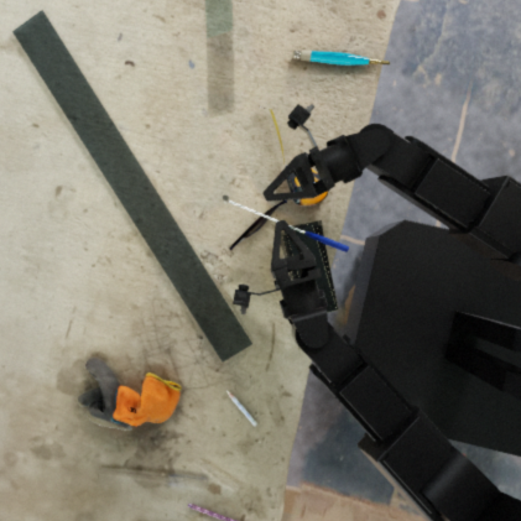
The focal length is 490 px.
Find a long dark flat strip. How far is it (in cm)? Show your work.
Pixel: (152, 214)
Edges: (27, 20), (238, 352)
Size in pixels = √((238 − 27)² + (352 − 20)²) = 393 px
True size ≈ 73.3 cm
Depth = focal length × true size ÷ size in pixels = 490 × 73.3 ÷ 393 = 91.4 cm
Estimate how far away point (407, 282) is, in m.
1.44
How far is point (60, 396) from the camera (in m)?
0.92
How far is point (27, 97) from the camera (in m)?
0.92
